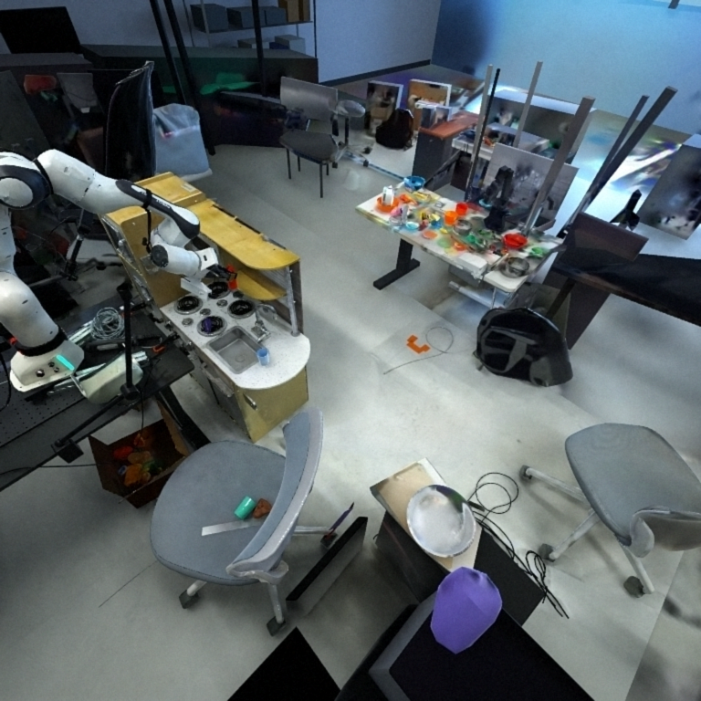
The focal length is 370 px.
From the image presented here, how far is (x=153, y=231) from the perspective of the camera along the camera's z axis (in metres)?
1.219

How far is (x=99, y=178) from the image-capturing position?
1.043 m

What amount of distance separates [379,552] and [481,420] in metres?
0.924

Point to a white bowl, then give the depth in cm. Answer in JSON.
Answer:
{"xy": [444, 512], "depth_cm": 121.7}

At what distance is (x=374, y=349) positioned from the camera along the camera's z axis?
244.8cm

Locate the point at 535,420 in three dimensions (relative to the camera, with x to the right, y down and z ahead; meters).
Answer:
(1.062, 0.401, 2.139)

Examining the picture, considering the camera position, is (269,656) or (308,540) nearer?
(269,656)

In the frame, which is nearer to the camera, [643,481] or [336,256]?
[643,481]

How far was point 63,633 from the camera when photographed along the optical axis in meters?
1.427

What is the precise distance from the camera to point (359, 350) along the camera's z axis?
2.437 m

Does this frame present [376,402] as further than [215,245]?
Yes

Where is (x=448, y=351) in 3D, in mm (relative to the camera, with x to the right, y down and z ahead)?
(648, 9, 2458)

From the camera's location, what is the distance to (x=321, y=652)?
56.01 inches

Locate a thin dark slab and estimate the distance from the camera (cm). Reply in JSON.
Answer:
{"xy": [338, 562], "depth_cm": 140.1}

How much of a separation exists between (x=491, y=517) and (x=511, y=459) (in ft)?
1.131

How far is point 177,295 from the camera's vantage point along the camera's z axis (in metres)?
1.850

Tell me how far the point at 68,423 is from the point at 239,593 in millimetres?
946

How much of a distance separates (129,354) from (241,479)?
2.054 ft

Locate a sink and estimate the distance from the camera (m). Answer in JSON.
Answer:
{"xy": [242, 353], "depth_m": 1.738}

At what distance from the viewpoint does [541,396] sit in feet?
7.384
